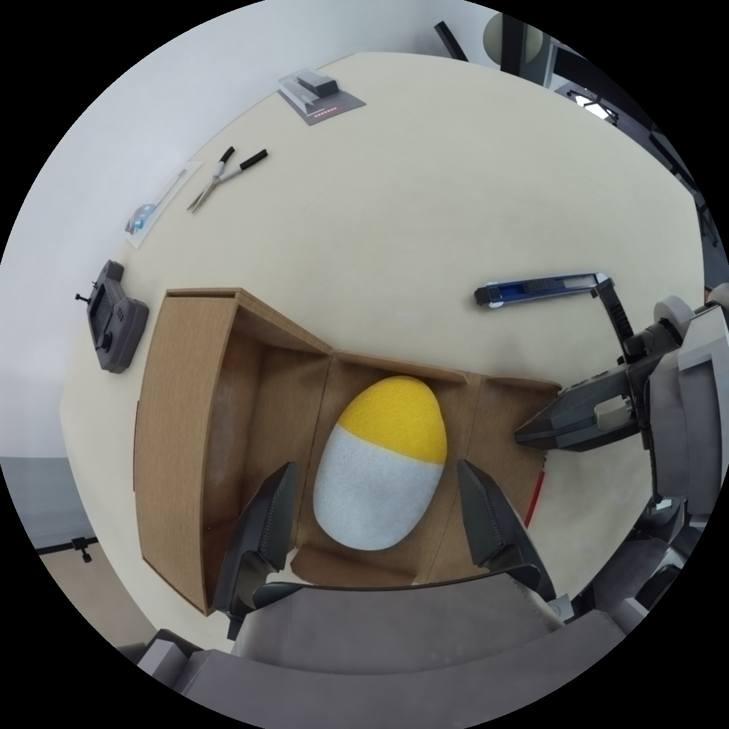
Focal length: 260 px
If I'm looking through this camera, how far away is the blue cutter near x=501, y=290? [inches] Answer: 6.0 inches, roughly.
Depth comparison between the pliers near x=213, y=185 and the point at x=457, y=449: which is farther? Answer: Probably the pliers near x=213, y=185.
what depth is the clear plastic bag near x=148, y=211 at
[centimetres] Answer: 26.6 centimetres, roughly.
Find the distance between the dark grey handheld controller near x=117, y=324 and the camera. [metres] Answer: About 0.203 metres from the camera.
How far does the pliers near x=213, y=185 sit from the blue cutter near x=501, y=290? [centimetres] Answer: Somewhere around 35.6 centimetres.
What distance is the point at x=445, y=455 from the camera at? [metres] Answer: 0.122 metres from the camera.
